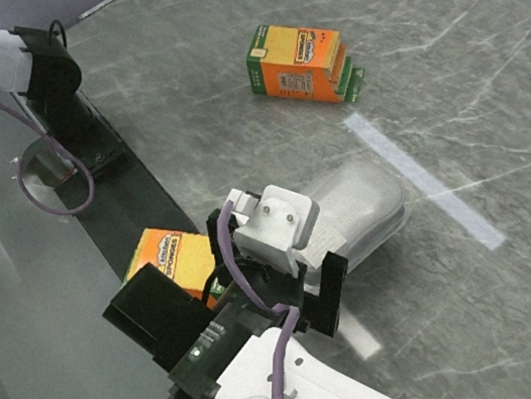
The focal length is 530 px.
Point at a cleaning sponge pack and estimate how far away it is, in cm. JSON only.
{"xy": [284, 71], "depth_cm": 75.1}
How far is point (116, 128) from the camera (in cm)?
81.8
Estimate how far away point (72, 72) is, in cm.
69.3
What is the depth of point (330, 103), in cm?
78.3
